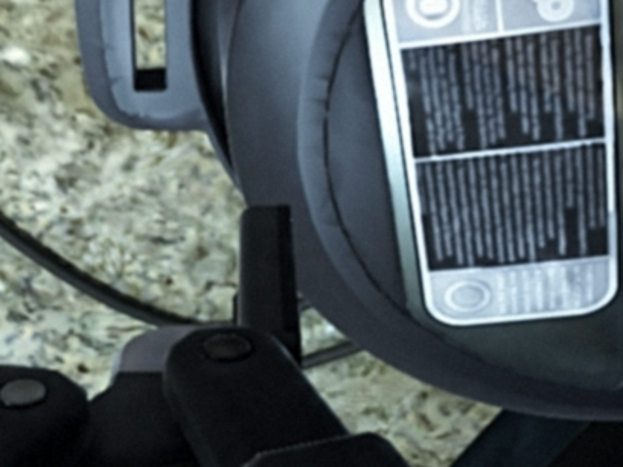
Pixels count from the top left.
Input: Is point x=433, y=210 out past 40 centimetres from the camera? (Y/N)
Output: N
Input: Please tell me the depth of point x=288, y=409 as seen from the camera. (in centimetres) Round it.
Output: 11 centimetres
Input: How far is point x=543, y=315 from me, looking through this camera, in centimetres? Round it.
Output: 34 centimetres
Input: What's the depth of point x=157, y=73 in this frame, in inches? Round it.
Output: 14 inches
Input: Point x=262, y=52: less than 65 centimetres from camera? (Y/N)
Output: Y
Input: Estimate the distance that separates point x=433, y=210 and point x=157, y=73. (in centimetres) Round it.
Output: 9 centimetres
